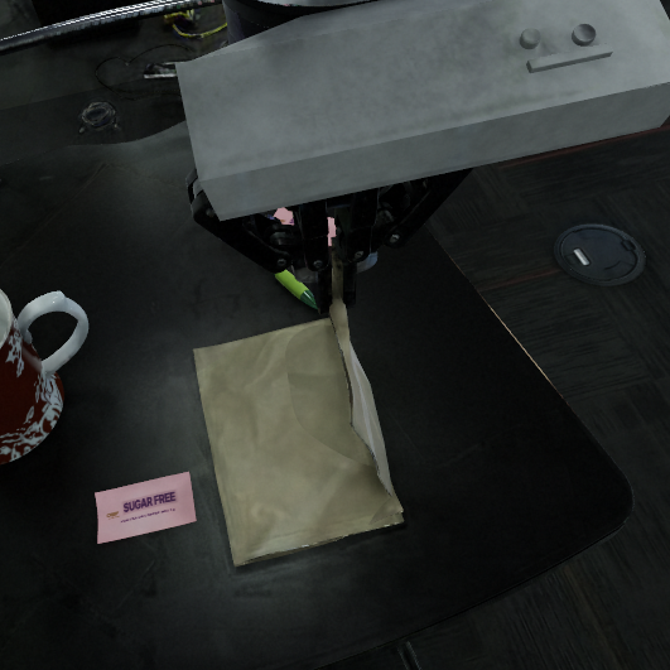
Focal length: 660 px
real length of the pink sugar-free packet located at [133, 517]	0.061 m
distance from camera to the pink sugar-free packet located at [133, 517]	0.417 m
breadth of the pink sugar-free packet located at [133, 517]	0.034 m
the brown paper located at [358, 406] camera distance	0.354 m
